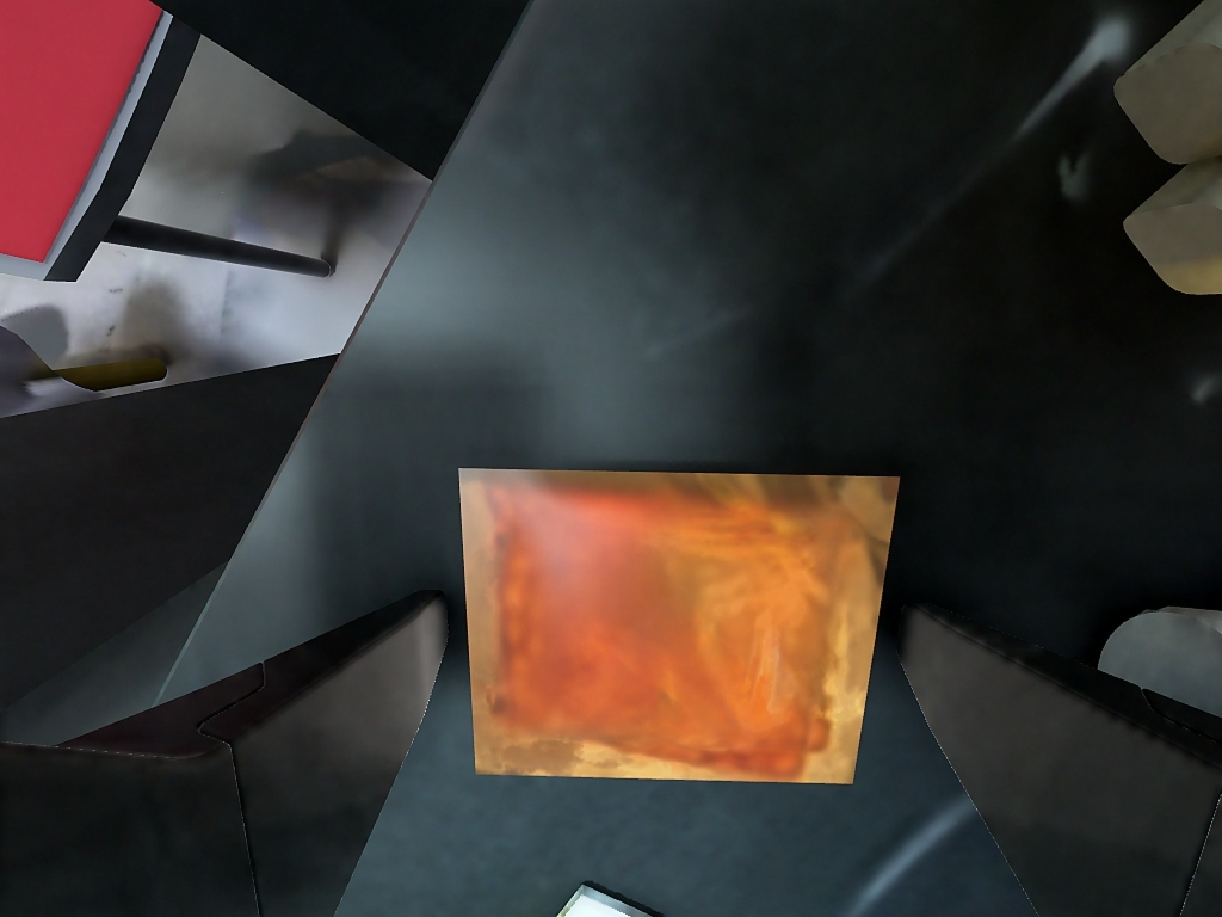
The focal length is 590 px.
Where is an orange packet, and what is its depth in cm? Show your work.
Position in the image: (617, 578)
Edges: (468, 622), (876, 630)
Apparent size = √((876 - 468)² + (630 - 622)²) = 408 px
Physical size ≈ 7.3 cm
Depth = focal length · physical size / apparent size = 590 · 7.3 / 408 = 10.6 cm
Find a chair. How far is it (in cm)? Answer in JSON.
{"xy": [177, 45], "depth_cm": 37.0}
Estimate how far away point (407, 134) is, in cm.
21.4
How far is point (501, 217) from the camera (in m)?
0.092
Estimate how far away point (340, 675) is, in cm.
7.1
